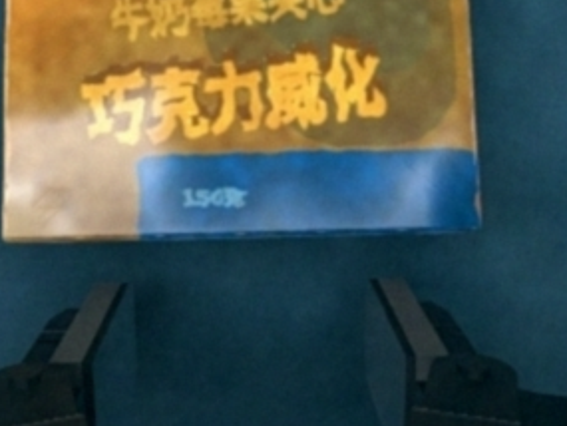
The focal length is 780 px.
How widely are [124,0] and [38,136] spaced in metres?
0.03

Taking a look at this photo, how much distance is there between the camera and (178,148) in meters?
0.14

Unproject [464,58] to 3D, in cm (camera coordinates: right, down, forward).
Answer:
(3.3, -2.9, 14.2)

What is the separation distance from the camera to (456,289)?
16.9 centimetres

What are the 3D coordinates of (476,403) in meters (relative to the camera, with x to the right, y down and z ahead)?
(0.025, 0.024, 0.104)

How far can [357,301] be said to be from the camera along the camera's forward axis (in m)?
0.17

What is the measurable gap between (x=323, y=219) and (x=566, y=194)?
0.205 feet

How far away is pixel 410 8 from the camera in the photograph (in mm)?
142

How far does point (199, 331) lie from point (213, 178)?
41 millimetres

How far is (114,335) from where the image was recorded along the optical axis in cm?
13.5

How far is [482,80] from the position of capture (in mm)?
171

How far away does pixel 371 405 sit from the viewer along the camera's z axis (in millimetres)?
167

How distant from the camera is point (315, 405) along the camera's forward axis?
16.7 centimetres

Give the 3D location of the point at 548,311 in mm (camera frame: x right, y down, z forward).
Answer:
(56, 21, 170)

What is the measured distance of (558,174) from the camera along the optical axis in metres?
0.17
